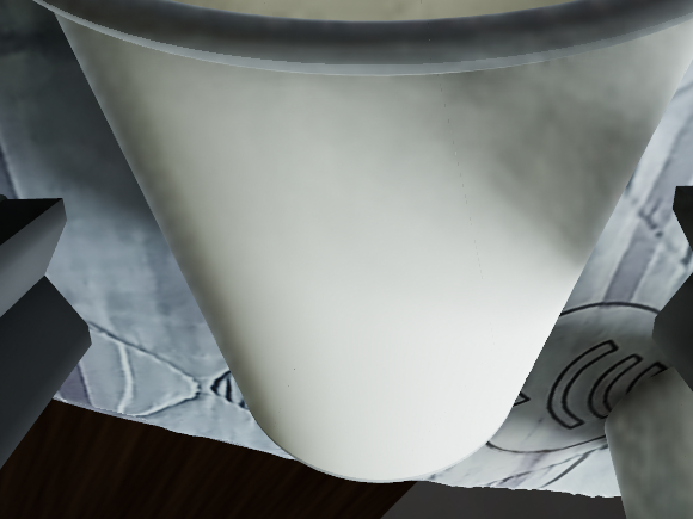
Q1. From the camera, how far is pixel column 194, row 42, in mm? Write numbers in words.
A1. Forty-one millimetres

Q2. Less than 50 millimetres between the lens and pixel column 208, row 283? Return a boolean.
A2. False

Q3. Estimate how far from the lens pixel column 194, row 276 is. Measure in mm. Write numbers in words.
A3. Seventy-nine millimetres

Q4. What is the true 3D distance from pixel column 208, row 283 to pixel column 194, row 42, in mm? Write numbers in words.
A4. Thirty-nine millimetres

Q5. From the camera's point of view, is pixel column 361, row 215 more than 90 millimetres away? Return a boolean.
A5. False

